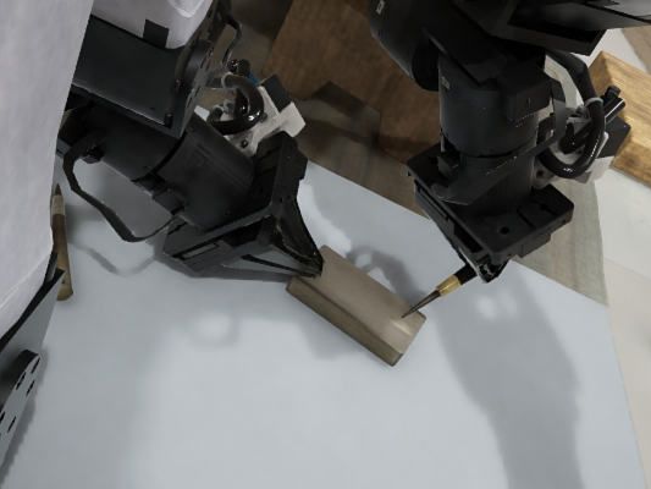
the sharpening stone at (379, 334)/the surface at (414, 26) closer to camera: surface at (414, 26)
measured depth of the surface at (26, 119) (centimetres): 17.4
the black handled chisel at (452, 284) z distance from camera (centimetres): 52.2
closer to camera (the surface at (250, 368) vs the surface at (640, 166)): surface at (250, 368)
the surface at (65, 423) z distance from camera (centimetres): 37.7
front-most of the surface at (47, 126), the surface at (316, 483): surface at (47, 126)
